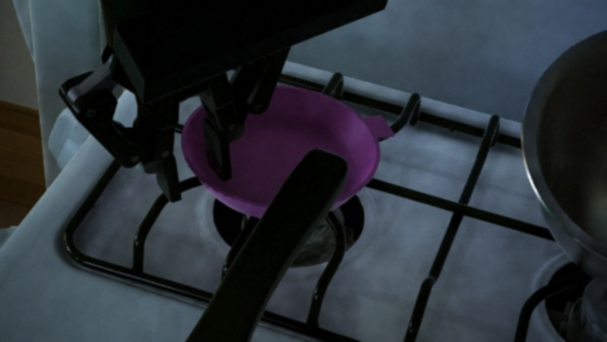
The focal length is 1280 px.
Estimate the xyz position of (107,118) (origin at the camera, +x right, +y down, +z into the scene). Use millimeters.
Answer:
(-106, -28, 691)

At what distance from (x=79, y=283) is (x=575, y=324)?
1.032 ft

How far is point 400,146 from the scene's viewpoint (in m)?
0.93

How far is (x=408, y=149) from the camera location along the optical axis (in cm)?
92.9

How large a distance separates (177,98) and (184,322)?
142mm

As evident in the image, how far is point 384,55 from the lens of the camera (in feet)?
3.38

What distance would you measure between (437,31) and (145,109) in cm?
34.6

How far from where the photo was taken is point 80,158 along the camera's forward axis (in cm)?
86.8

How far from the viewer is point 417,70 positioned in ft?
3.38

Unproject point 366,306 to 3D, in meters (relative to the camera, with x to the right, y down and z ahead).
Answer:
(0.040, 0.086, 0.814)

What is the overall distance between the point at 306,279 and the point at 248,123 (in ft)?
0.37

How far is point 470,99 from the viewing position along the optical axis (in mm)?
1028

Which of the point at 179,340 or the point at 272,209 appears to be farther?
the point at 179,340

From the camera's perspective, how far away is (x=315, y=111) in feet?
2.81

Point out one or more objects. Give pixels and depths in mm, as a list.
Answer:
- stove grate [492, 135]: 870 mm
- black frying pan [281, 250]: 656 mm

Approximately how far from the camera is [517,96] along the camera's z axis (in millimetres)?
1010

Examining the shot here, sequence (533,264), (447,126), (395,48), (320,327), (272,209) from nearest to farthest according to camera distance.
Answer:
(272,209) < (320,327) < (533,264) < (447,126) < (395,48)

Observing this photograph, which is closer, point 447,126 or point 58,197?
point 58,197
